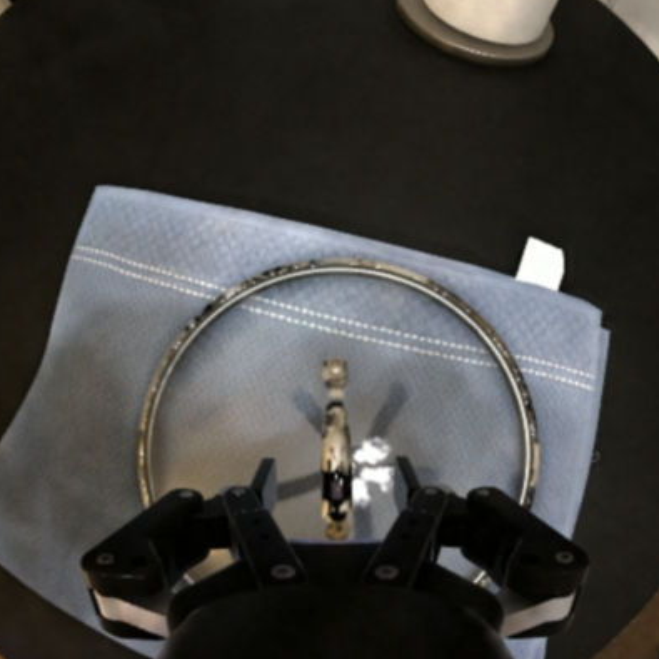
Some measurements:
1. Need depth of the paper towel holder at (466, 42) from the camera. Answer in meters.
0.300
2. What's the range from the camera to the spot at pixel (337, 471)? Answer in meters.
0.179
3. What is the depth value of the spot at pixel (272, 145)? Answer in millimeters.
296
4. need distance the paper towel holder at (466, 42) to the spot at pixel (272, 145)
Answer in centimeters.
20.5
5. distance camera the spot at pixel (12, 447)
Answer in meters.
0.244
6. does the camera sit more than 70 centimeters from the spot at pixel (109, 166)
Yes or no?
No
